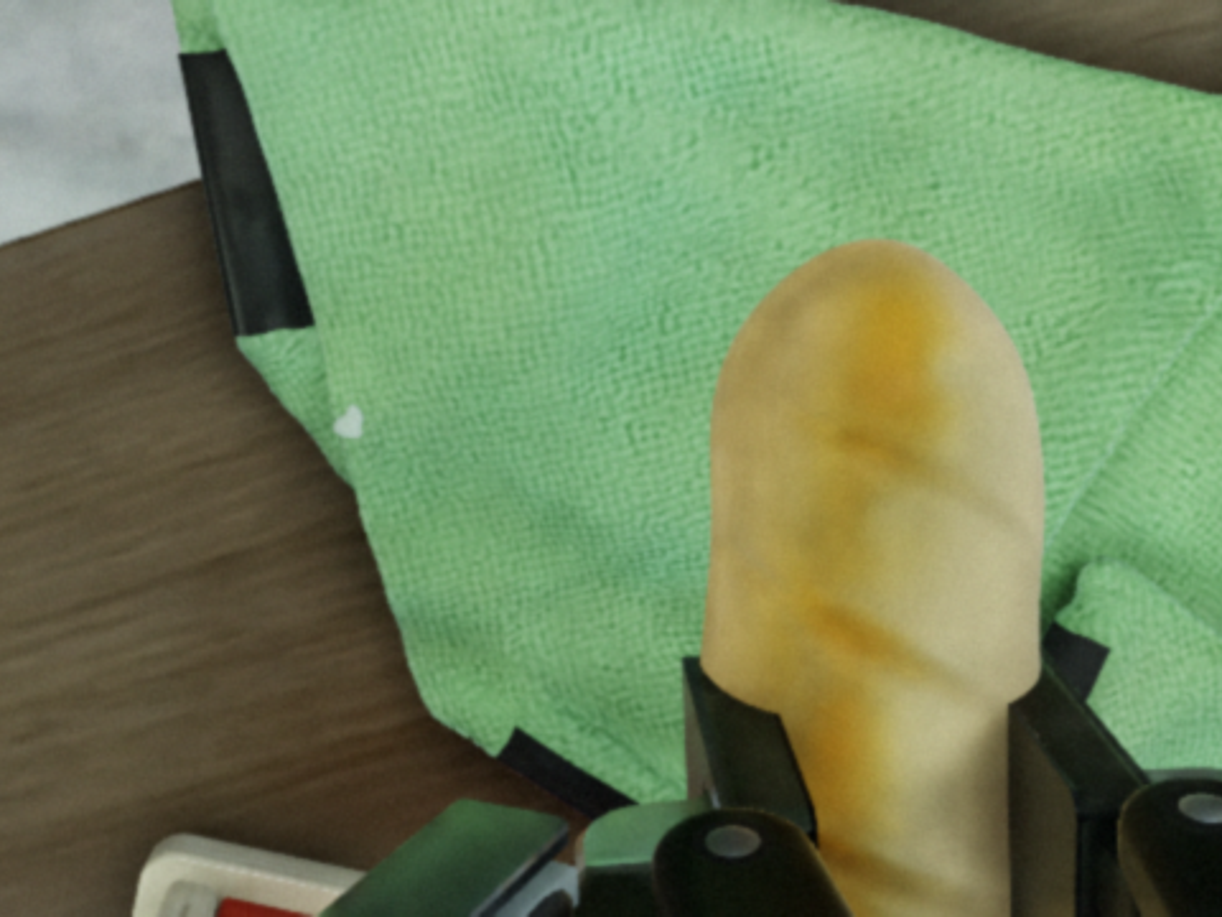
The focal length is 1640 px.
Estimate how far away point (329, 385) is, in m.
0.28
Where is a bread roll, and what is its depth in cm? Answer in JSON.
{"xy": [894, 360], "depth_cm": 13.6}
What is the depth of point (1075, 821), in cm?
13.0
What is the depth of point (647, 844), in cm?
13.2
